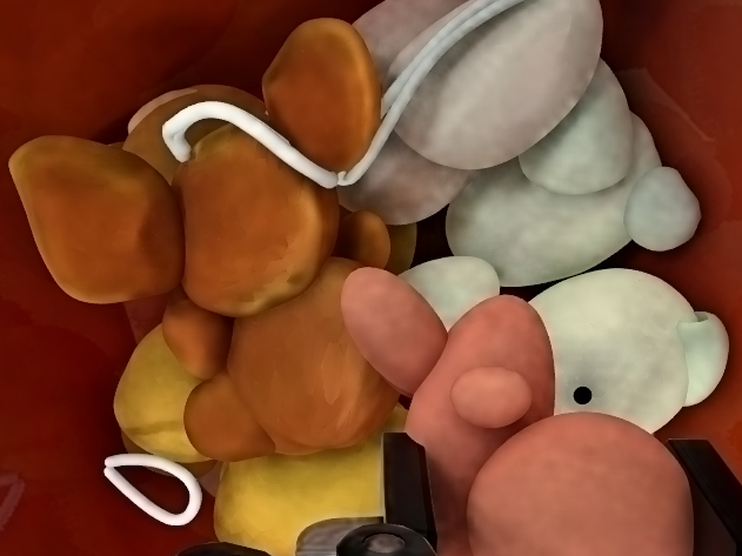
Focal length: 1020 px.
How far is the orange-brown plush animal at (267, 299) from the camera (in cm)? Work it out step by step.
Physical size ≈ 6.6 cm
Edge pixels: (185, 108), (332, 448)
Size in the image = √((332 - 185)² + (448 - 108)²) = 370 px
Distance = focal length · physical size / size in the image = 1020 · 6.6 / 370 = 18.2 cm
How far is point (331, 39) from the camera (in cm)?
17.4
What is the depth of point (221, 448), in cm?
19.2
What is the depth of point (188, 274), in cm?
18.2
